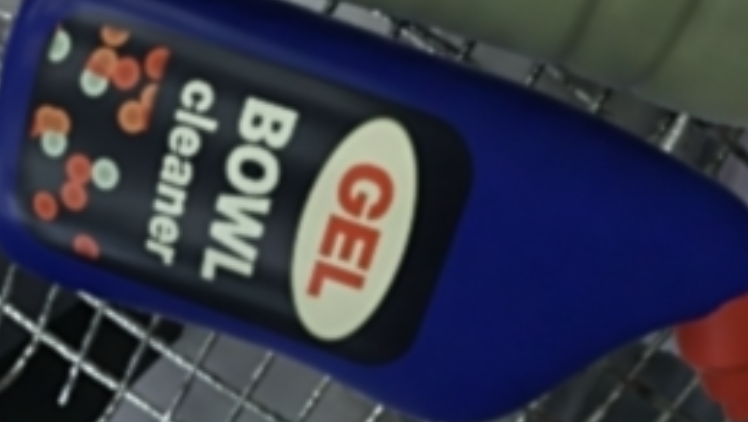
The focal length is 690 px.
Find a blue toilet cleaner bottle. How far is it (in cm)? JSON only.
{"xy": [434, 229], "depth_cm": 14.0}
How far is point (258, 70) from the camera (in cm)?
13.8
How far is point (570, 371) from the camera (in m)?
0.152
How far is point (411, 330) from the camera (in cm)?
14.7
